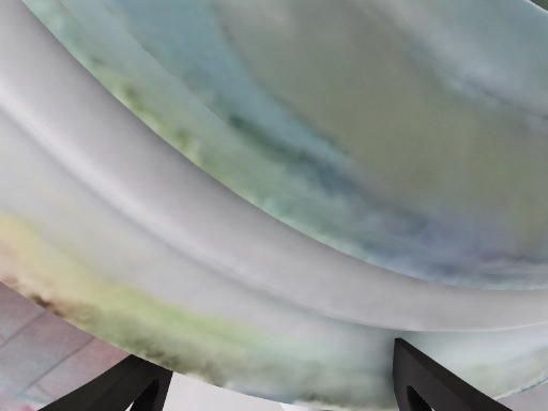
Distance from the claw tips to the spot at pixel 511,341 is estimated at 0.094 m.
